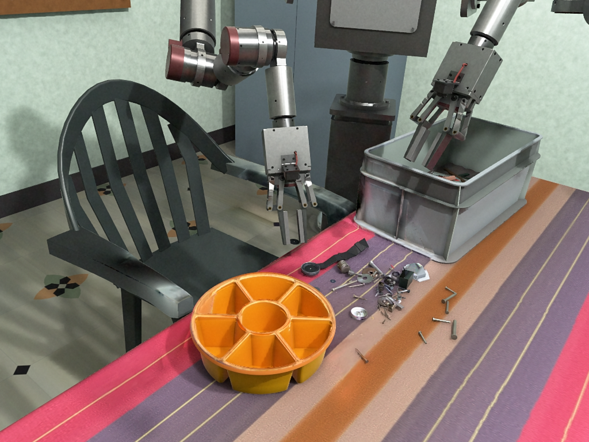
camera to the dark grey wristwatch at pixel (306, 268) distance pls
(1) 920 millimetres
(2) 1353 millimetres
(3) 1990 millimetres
(1)
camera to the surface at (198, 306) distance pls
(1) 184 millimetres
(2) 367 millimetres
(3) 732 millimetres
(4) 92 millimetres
(3)
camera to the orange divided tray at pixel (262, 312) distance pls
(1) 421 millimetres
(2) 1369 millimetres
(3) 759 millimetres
(3)
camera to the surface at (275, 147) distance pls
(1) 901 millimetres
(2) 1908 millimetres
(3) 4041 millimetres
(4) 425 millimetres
(1)
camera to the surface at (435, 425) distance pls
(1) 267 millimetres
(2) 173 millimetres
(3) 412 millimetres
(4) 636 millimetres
(4)
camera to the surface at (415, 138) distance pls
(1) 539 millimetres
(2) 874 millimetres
(2)
